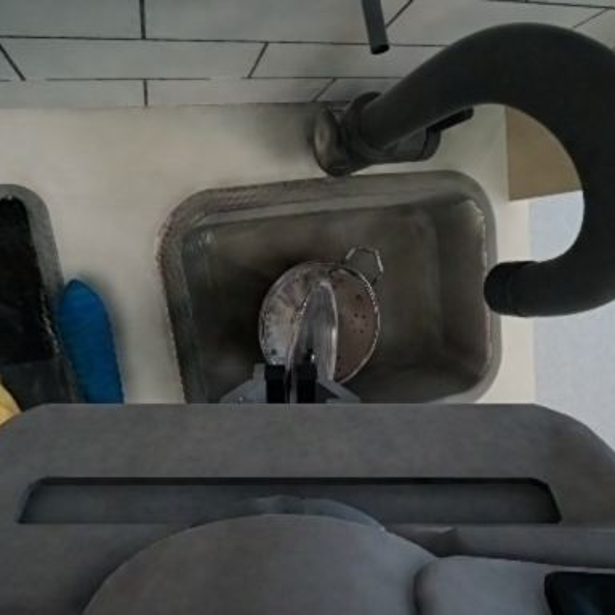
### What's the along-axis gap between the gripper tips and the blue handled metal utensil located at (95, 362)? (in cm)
Approx. 1.3 centimeters.

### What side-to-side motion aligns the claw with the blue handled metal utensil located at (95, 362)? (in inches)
Left 4.1 inches.

